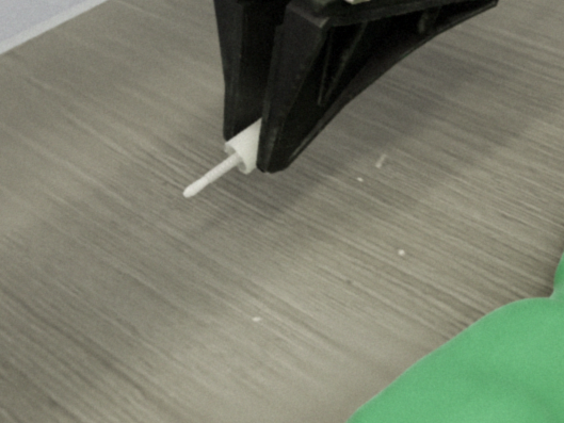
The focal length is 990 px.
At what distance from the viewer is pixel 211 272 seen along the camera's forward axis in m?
0.44

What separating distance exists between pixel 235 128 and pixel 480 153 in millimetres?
139

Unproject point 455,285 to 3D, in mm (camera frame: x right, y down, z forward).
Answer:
(75, 32, 423)

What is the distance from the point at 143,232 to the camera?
0.46m

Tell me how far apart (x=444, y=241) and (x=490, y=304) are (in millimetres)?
43

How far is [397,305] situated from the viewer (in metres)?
0.42

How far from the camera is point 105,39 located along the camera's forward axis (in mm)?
603

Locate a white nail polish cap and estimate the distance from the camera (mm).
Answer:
(244, 145), 411 mm

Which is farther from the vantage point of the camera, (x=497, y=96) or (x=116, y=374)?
(x=497, y=96)

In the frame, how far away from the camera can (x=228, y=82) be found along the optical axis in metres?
0.41

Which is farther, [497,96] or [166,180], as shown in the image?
[497,96]

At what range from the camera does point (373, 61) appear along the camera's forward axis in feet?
1.34

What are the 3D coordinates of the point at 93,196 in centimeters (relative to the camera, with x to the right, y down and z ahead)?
(-9.2, -0.7, 48.8)

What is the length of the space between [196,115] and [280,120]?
0.492 ft

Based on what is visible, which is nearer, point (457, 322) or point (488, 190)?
point (457, 322)

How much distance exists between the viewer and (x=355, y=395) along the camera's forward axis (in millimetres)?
382

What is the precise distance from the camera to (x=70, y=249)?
459mm

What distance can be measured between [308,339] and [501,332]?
9.1 cm
